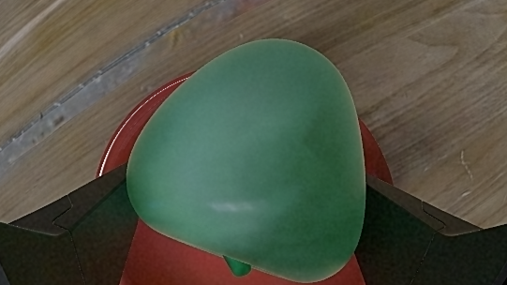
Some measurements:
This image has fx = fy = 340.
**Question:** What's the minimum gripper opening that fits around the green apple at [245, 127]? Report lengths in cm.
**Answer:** 5.7 cm

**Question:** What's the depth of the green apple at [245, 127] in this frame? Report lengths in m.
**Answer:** 0.069 m

